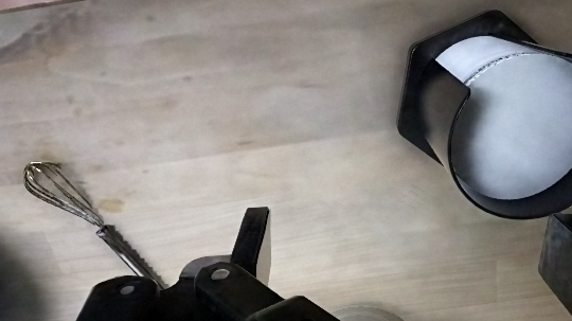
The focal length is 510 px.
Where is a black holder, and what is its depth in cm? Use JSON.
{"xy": [433, 111], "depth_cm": 22.5}
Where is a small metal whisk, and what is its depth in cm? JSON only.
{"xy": [138, 270], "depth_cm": 31.4}
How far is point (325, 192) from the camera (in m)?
0.301
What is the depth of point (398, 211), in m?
0.307
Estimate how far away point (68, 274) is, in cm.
32.2
